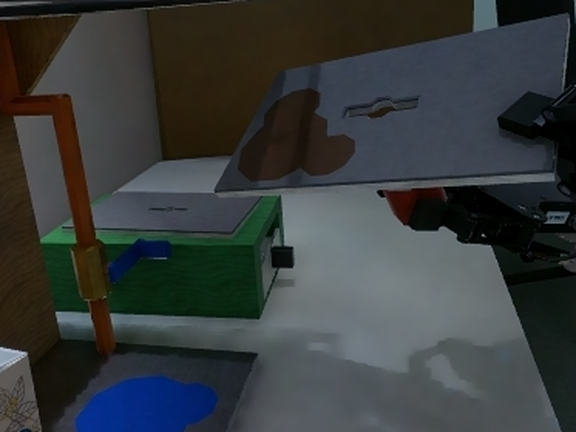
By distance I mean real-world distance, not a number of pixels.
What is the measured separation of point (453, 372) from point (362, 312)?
109 mm

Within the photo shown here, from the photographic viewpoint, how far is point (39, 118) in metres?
0.734

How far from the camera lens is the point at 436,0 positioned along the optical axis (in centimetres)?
107.6

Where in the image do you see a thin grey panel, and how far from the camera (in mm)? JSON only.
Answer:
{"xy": [159, 209], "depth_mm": 581}

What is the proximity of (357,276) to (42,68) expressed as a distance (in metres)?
0.356

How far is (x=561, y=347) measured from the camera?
171.5 centimetres

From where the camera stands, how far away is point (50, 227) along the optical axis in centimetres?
76.1

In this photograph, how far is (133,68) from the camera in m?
0.999

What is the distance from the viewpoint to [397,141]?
280 mm

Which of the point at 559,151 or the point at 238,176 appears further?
the point at 238,176

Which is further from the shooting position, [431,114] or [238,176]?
[238,176]

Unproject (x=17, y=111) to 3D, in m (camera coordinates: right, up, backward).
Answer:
(-0.194, 0.075, -0.395)

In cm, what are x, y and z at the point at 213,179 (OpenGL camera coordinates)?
(-12.7, 6.2, -96.1)

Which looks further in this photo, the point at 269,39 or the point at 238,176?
the point at 269,39

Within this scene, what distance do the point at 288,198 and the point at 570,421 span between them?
3.439 feet

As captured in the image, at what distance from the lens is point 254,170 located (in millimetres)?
318

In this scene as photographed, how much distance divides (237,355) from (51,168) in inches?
18.04

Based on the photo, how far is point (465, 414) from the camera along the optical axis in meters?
0.391
